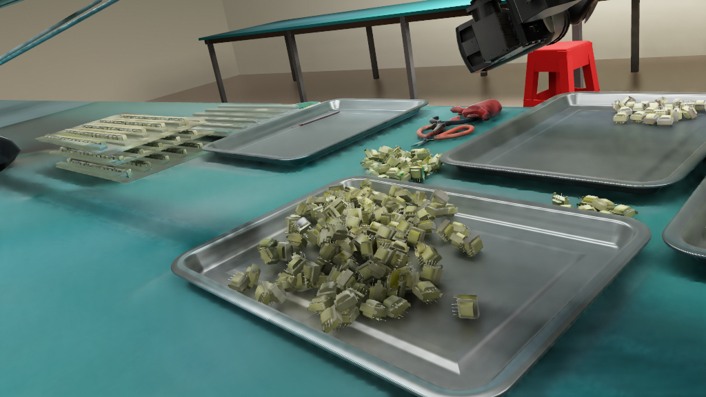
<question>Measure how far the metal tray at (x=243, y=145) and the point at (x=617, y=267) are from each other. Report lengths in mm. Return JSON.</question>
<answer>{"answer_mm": 787}</answer>
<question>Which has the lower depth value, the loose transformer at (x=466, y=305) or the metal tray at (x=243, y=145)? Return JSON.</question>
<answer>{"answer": "loose transformer"}</answer>
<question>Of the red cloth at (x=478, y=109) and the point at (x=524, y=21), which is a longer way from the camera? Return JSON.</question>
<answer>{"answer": "red cloth at (x=478, y=109)"}</answer>
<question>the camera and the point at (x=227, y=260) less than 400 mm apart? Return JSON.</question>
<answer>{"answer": false}</answer>
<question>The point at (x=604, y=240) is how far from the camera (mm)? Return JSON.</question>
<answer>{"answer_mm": 501}</answer>
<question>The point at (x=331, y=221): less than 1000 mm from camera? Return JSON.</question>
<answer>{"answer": true}</answer>
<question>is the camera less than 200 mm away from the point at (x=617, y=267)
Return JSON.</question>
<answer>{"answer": false}</answer>
